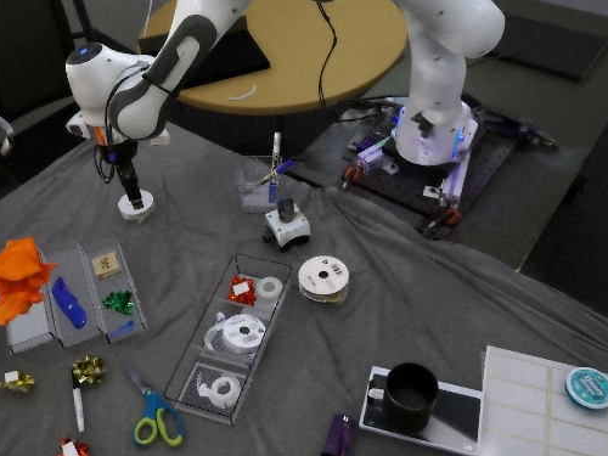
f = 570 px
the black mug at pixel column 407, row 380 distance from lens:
0.95 meters
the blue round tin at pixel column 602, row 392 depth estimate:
0.98 meters
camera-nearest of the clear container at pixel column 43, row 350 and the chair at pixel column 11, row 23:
the clear container
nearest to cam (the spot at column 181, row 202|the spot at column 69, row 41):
the spot at column 181, row 202
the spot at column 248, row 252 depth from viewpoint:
1.25 meters
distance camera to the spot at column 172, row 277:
1.20 meters
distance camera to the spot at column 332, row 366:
1.05 meters
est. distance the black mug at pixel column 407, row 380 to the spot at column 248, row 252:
0.46 meters
